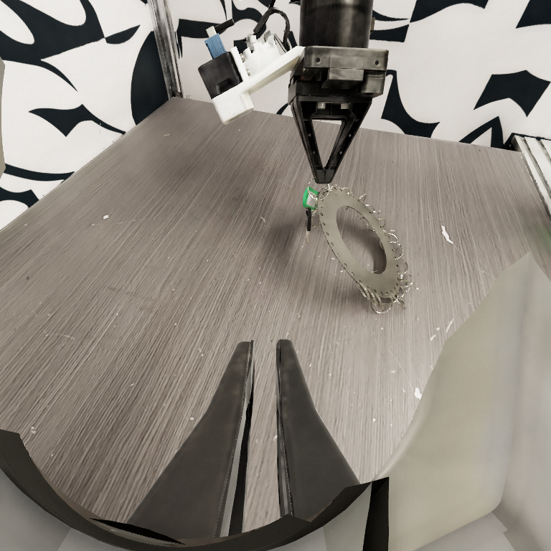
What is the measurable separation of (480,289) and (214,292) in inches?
12.05

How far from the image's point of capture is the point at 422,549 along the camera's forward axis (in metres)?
0.02

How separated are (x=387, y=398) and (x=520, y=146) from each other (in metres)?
0.60

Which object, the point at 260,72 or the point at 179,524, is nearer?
the point at 179,524

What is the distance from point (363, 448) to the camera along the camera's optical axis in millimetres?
239

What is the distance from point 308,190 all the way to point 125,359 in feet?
0.79

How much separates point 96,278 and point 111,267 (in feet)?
0.06

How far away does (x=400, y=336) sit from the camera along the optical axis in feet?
1.00

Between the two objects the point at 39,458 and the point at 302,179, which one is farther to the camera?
the point at 302,179

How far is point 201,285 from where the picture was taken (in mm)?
336

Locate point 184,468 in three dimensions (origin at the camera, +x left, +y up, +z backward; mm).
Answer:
(19, -41, -63)

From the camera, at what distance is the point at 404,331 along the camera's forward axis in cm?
30.8

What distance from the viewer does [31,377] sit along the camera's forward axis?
0.868 ft

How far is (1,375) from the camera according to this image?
0.27 meters

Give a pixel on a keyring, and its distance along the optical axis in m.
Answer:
(330, 206), 0.314 m

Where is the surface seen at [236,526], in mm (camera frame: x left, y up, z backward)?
(12, -74, -88)

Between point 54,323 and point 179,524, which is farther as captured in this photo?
point 54,323

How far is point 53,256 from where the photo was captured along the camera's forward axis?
356 mm
